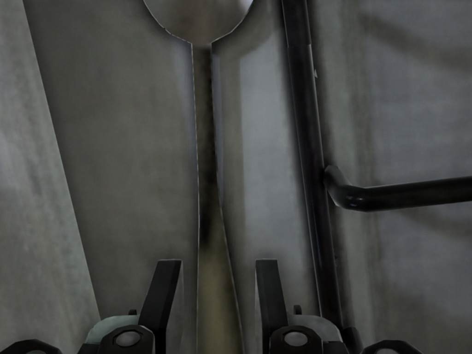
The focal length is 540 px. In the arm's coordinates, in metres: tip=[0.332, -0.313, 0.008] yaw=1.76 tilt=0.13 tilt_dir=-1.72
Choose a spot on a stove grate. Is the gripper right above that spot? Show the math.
Stove grate: at (295, 29)
Going straight down, the gripper lands at: (225, 268)
Offset right in the picture ≈ 0.020 m
Offset up in the picture ≈ 0.074 m
Picture right, in the arm's axes = (cos(yaw), sin(yaw)) = (cos(1.76), sin(1.76)) = (-0.188, 0.982)
Picture up, in the arm's axes = (-sin(yaw), cos(yaw)) = (-0.982, -0.188)
Move = offset right * picture right + offset up * picture up = 0.020 * (-0.188, 0.982) + 0.074 * (-0.982, -0.188) = (-0.076, 0.006) m
New position = tip + move = (0.332, -0.313) + (-0.076, 0.006) = (0.256, -0.307) m
Length of the move = sqrt((-0.076)^2 + 0.006^2) = 0.076 m
Lined up (within 0.02 m)? 0.076 >= 0.02, so no
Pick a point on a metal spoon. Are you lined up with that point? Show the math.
Metal spoon: at (184, 18)
Going straight down, the gripper lands at: (225, 268)
Offset right in the picture ≈ -0.012 m
Offset up in the picture ≈ 0.078 m
Picture right, in the arm's axes = (cos(yaw), sin(yaw)) = (cos(1.76), sin(1.76)) = (-0.188, 0.982)
Picture up, in the arm's axes = (-sin(yaw), cos(yaw)) = (-0.982, -0.188)
Move = offset right * picture right + offset up * picture up = -0.012 * (-0.188, 0.982) + 0.078 * (-0.982, -0.188) = (-0.074, -0.026) m
New position = tip + move = (0.332, -0.313) + (-0.074, -0.026) = (0.258, -0.339) m
Length of the move = sqrt((-0.074)^2 + (-0.026)^2) = 0.078 m
Lined up (within 0.02 m)? 0.078 >= 0.02, so no
